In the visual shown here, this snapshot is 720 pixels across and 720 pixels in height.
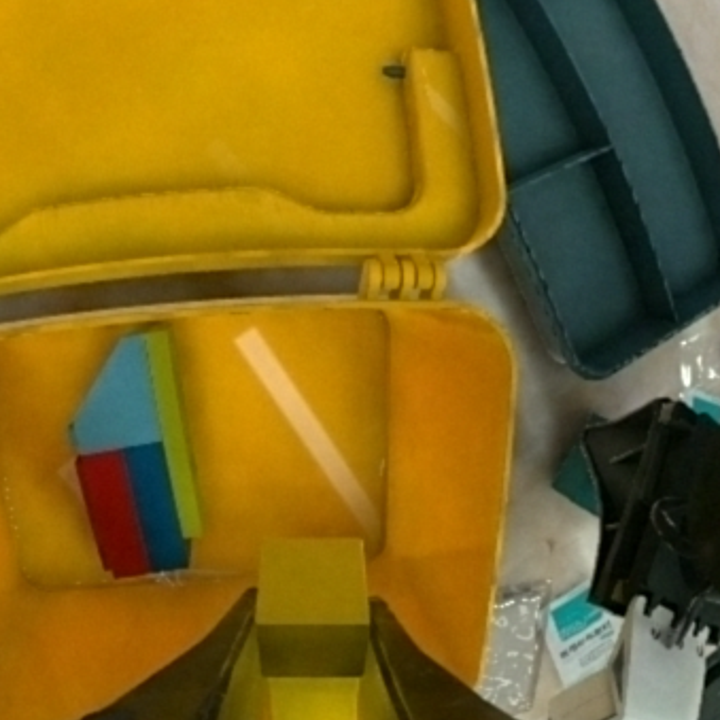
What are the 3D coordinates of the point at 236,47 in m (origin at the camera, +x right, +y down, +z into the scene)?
(-0.041, -0.114, 0.190)

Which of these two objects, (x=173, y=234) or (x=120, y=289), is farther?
(x=120, y=289)

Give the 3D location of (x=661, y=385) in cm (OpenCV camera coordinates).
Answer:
(18.9, 0.8, 34.0)

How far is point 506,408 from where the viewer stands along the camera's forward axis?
0.585ft

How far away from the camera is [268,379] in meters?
0.28

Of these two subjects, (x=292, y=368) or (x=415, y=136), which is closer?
(x=415, y=136)

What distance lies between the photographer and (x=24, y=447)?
26.0cm

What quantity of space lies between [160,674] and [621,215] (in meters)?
0.32

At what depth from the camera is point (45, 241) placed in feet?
0.53

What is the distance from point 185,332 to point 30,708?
183mm

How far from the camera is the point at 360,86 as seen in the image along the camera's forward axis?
19.8 centimetres

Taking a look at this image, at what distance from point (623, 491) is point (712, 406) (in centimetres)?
14.0

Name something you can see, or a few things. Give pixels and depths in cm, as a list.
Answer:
- yellow toy block (313, 687): 12.9 cm
- dark teal divided tray (631, 241): 30.8 cm

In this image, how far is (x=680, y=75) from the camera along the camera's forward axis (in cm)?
28.5

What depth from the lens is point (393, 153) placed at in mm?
198

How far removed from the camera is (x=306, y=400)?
11.42 inches

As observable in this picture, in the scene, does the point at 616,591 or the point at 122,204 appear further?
the point at 616,591

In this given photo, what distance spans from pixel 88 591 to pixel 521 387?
26.1 centimetres
